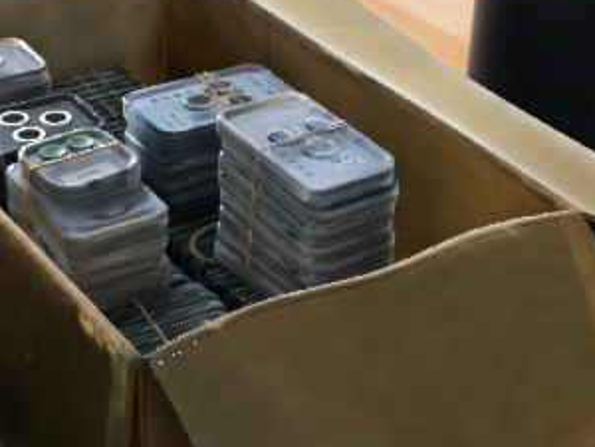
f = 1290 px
Operator: Which is closest to the camera between point (x=42, y=316) and point (x=469, y=217)? Tell me briefly.
Robot: Point (x=42, y=316) sits closer.
Operator: Check which of point (x=18, y=149) and the open cardboard box at (x=447, y=358) is farther from the camera. Tell me briefly.
Robot: I'd go with point (x=18, y=149).
Operator: Distance of point (x=276, y=144) from the lens (metres)? Tell me briefly.
Robot: Looks like 0.632 m.
Operator: Tell me the distance between the camera and point (x=393, y=14). I need it in metres. Tell me briefly.
Robot: Around 2.171 m.
Operator: Does point (x=308, y=24) lie farther from the camera than point (x=564, y=273)? Write 1 for yes and 0 for no.
Robot: 1
